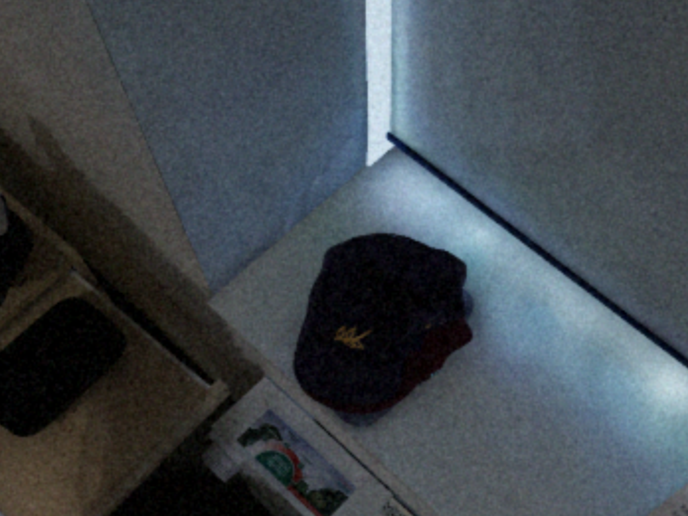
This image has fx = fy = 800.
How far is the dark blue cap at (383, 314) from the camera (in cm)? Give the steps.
Physical size: about 24.3 cm
Edge pixels: (354, 403), (409, 237)
Size in pixels = sqrt((409 - 354)^2 + (403 - 237)^2) = 175 px
Distance = focal length * physical size / size in pixels = 800 * 24.3 / 175 = 111.1 cm
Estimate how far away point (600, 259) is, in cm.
113.9
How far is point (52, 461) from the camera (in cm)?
122.1
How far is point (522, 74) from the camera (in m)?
0.989
